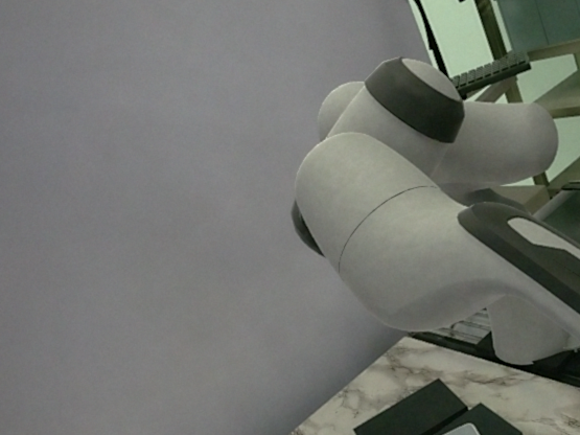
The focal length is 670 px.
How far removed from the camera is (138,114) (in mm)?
1031

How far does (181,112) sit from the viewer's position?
1063mm

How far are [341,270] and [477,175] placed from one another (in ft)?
1.32

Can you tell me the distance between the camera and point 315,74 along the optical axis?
1178 millimetres

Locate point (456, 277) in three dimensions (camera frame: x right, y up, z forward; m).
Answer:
(0.112, -0.040, 0.440)

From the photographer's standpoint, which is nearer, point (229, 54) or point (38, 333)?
point (38, 333)

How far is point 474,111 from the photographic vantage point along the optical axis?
849 millimetres

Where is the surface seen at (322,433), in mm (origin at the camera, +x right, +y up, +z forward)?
(53, -356, 1086)

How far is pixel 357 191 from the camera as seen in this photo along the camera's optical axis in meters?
0.51

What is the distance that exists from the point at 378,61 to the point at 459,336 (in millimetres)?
526

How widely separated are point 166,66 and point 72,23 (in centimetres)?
13.8

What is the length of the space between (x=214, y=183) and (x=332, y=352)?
1.250ft

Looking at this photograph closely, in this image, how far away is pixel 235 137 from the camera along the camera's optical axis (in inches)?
43.63

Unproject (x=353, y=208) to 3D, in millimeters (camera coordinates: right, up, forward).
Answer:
(49, 7, 509)

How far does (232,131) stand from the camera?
1.10m

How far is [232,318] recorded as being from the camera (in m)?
1.12

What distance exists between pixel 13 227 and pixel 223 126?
1.120 feet

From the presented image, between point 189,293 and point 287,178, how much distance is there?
0.26 meters

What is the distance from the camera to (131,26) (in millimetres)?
1022

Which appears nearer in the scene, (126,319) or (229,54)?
(126,319)
